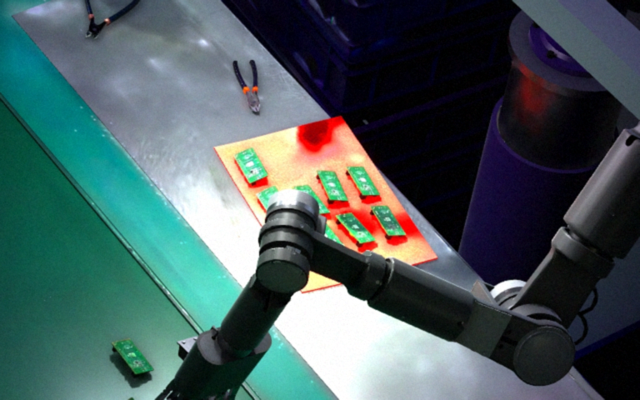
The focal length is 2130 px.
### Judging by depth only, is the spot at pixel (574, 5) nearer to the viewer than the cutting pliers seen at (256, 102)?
yep

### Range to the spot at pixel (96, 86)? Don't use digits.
two hundred ninety-five centimetres

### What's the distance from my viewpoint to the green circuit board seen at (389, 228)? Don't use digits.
two hundred seventy-nine centimetres

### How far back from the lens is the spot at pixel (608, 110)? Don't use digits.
two hundred eighty-four centimetres

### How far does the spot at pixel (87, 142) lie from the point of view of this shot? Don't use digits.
two hundred eighty-seven centimetres

